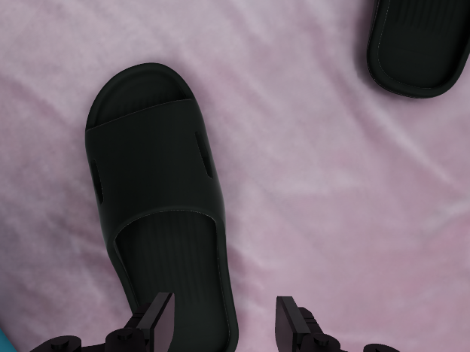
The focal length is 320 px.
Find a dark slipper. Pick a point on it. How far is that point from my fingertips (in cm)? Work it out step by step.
Where the fingertips would meet: pixel (224, 318), depth ≈ 14.6 cm
Dark slipper: pixel (137, 174), depth ≈ 23.5 cm
Forward = object depth - fingertip depth = 23.5 - 14.6 = 8.9 cm
Right of the fingertips ≈ -6.7 cm
Down from the fingertips ≈ -7.2 cm
Straight-line distance = √(forward² + right² + down²) = √(8.9² + (-6.7)² + (-7.2)²) = 13.3 cm
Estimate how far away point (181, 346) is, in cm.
28.8
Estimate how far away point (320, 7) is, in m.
0.294
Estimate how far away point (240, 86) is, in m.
0.295
